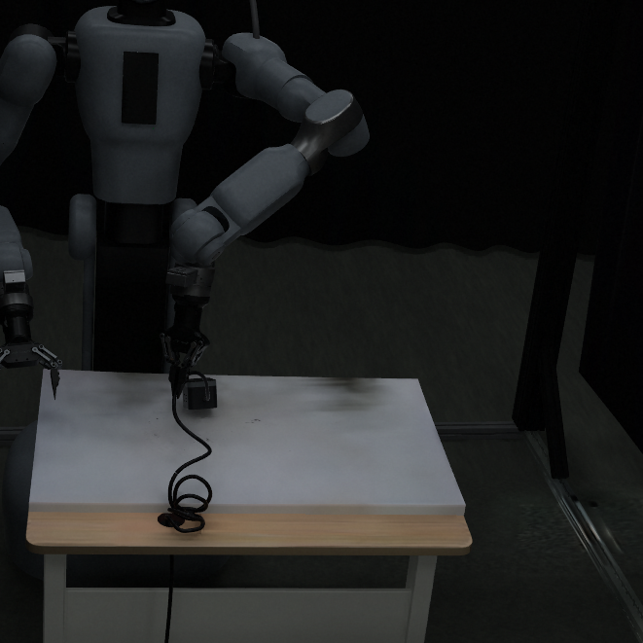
- What is the distance between the spot at pixel x=171, y=140 and the spot at pixel x=112, y=112, measured point to point?
A: 0.07m
B: 0.26m
C: 0.13m
D: 0.49m
- C: 0.13m
- Under 2m from the camera, the spot at pixel x=161, y=248?
A: No
B: Yes
- A: No
- Estimate how far from the lens the spot at pixel x=171, y=140 is.
A: 3.03m
B: 1.86m
- A: 3.03m
- How far is it from the spot at pixel x=200, y=241 over to the spot at pixel x=116, y=301?
A: 0.96m
B: 0.37m
C: 0.60m
D: 1.53m
- C: 0.60m
- Which is at a greater distance from the camera, the spot at pixel x=200, y=241 or the spot at pixel x=116, y=301?
A: the spot at pixel x=116, y=301
B: the spot at pixel x=200, y=241
- A: the spot at pixel x=116, y=301
